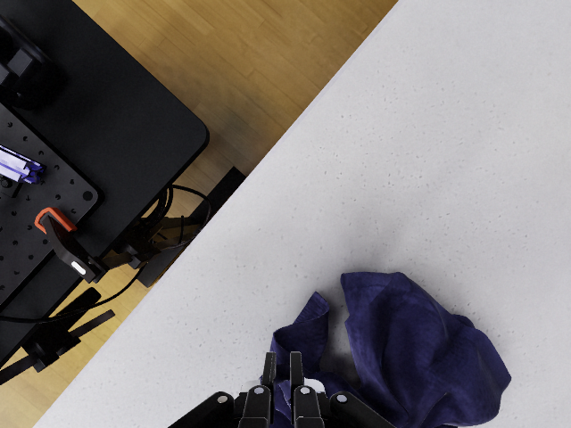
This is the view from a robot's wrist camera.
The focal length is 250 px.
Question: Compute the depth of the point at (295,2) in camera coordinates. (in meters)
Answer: 1.105 meters

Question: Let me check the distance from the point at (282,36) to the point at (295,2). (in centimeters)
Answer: 15.9 centimeters

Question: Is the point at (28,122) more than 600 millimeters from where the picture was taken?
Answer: No

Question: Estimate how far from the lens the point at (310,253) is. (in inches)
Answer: 9.8 inches

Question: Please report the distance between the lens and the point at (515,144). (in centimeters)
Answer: 25.0 centimeters

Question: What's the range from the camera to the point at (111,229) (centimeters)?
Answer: 32.0 centimeters

